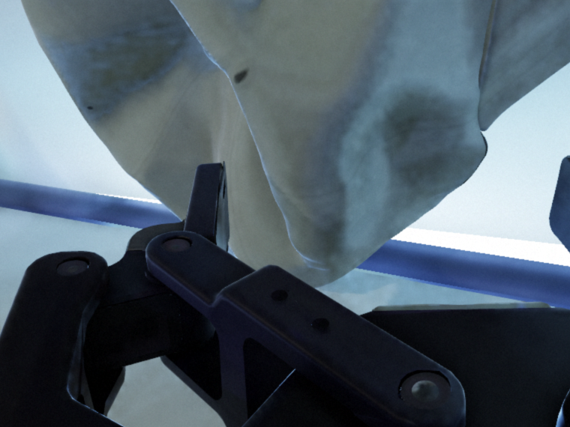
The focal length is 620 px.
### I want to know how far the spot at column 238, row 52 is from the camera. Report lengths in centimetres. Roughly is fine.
About 15 centimetres.

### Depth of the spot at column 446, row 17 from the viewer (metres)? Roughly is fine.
About 0.16 metres.

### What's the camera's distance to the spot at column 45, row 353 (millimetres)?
About 91 millimetres.

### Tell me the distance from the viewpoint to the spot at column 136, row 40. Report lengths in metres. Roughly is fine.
About 0.22 metres.

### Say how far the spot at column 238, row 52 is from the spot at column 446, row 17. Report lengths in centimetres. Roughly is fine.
About 5 centimetres.

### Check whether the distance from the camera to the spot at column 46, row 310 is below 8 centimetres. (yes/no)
No.

